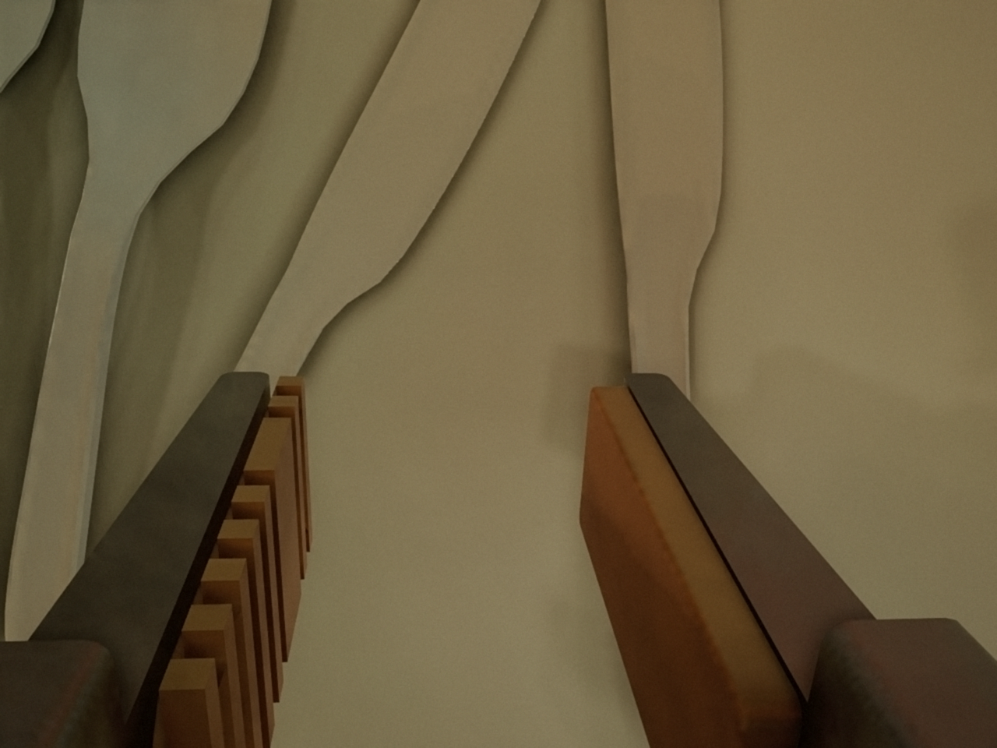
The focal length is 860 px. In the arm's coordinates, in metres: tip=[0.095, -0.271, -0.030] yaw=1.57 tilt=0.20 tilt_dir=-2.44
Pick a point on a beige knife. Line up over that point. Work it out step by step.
Beige knife: at (683, 75)
Spot straight below the gripper: (484, 336)
Error right in the picture: about 0.026 m
Error up in the picture: about 0.037 m
Picture right, in the arm's axes = (cos(yaw), sin(yaw)) = (cos(1.57), sin(1.57)) = (0.001, 1.000)
Picture up, in the arm's axes = (-sin(yaw), cos(yaw)) = (-1.000, 0.001)
Move = error right * picture right + error up * picture up = 0.026 * (0.001, 1.000) + 0.037 * (-1.000, 0.001) = (-0.037, 0.026) m
Target = tip + move = (0.095, -0.271) + (-0.037, 0.026) = (0.058, -0.245) m
Distance to move = sqrt((-0.037)^2 + 0.026^2) = 0.045 m
Lined up before the move (within 0.02 m)? 0.045 >= 0.02, so no
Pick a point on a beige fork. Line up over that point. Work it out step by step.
Beige fork: at (176, 92)
Spot straight below the gripper: (484, 336)
Error right in the picture: about -0.044 m
Error up in the picture: about 0.034 m
Picture right, in the arm's axes = (cos(yaw), sin(yaw)) = (cos(1.57), sin(1.57)) = (0.001, 1.000)
Picture up, in the arm's axes = (-sin(yaw), cos(yaw)) = (-1.000, 0.001)
Move = error right * picture right + error up * picture up = -0.044 * (0.001, 1.000) + 0.034 * (-1.000, 0.001) = (-0.034, -0.044) m
Target = tip + move = (0.095, -0.271) + (-0.034, -0.044) = (0.061, -0.315) m
Distance to move = sqrt((-0.034)^2 + (-0.044)^2) = 0.056 m
Lined up before the move (within 0.02 m)? 0.056 >= 0.02, so no
